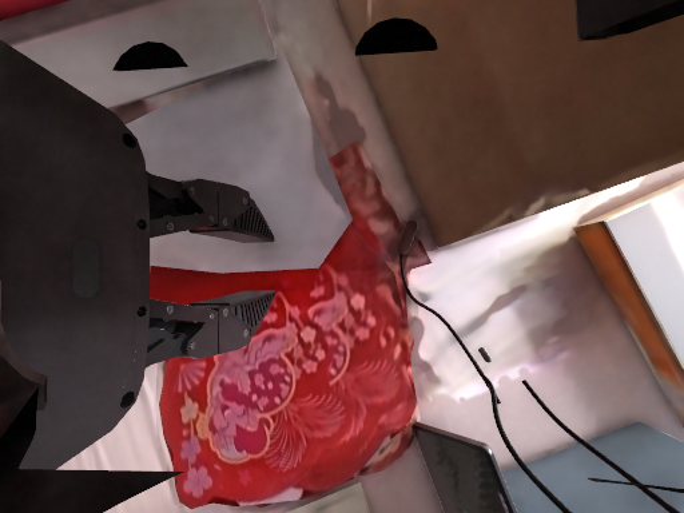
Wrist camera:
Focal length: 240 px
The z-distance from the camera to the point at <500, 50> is 0.108 m.
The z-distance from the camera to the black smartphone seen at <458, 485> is 0.195 m.
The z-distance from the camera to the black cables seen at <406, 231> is 0.233 m.
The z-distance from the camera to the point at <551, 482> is 0.198 m.
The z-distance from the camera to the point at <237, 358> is 0.230 m.
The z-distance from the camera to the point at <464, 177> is 0.164 m.
